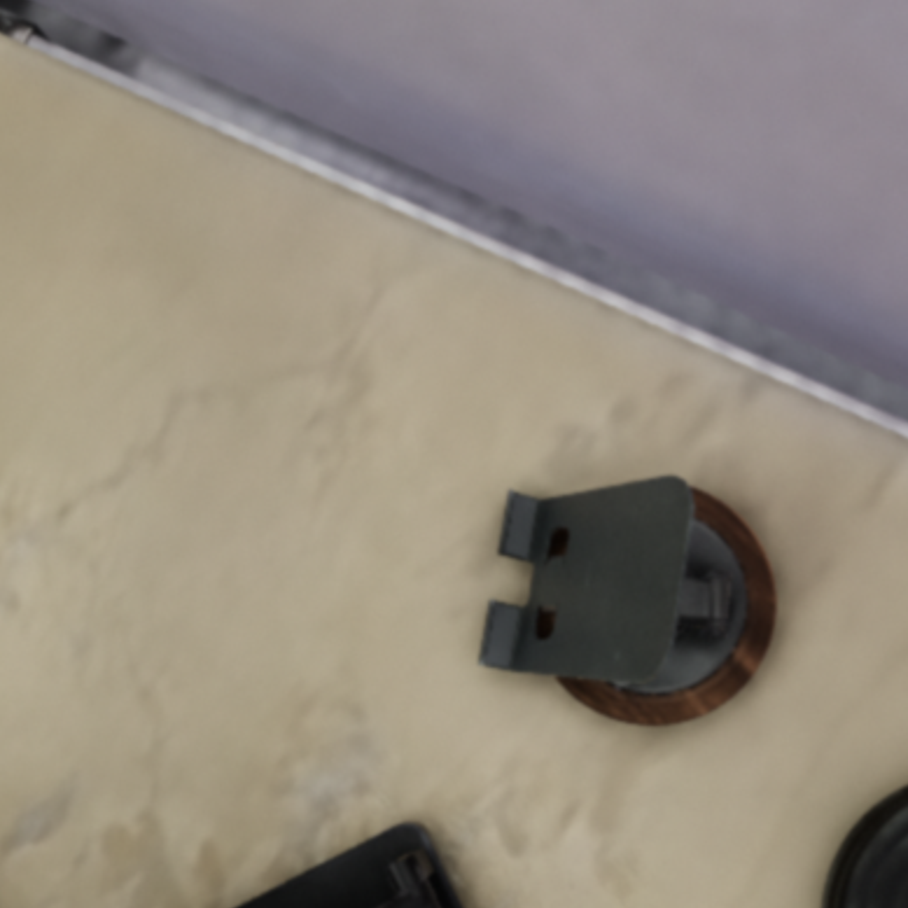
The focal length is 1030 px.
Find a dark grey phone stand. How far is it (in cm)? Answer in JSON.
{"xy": [657, 589], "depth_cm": 32.5}
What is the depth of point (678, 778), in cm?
39.6
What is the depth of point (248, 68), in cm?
47.2
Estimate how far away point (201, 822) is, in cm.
40.6
